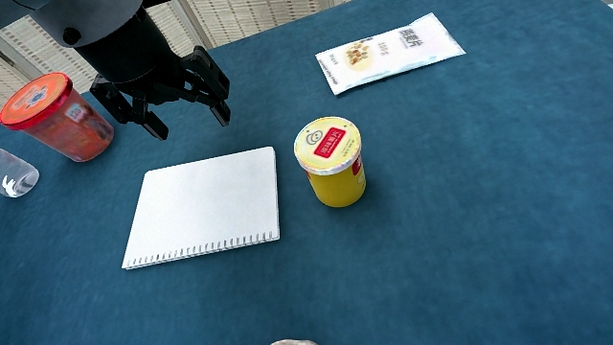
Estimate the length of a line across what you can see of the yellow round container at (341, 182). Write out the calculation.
Actual size ≈ 6.3 cm
Edges: (314, 191), (364, 176)
Size in pixels = √((364 - 314)² + (191 - 176)²) = 52 px
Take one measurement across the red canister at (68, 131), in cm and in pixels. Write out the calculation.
Actual size ≈ 9.8 cm
Edges: (52, 114), (93, 157)
Size in pixels = √((93 - 52)² + (157 - 114)²) = 59 px
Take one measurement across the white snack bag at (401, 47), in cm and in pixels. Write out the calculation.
Actual size ≈ 20.9 cm
Edges: (323, 73), (449, 32)
Size in pixels = √((449 - 323)² + (73 - 32)²) = 133 px
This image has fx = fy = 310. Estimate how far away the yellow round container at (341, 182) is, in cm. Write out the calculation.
Depth = focal length · actual size / size in pixels = 310 · 6.3 / 52 = 37.6 cm
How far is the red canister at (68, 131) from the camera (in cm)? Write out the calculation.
Depth = focal length · actual size / size in pixels = 310 · 9.8 / 59 = 51.5 cm
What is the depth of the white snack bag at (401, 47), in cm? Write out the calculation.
Depth = focal length · actual size / size in pixels = 310 · 20.9 / 133 = 48.7 cm
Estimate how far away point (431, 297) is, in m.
0.30
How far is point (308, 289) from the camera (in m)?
0.34
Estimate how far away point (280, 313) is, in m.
0.33
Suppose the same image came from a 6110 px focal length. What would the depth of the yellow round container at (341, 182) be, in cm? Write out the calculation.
Depth = focal length · actual size / size in pixels = 6110 · 6.3 / 52 = 740.2 cm
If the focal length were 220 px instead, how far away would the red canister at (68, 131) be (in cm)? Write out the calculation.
Depth = focal length · actual size / size in pixels = 220 · 9.8 / 59 = 36.5 cm
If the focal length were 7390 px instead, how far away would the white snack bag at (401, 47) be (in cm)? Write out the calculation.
Depth = focal length · actual size / size in pixels = 7390 · 20.9 / 133 = 1161.3 cm
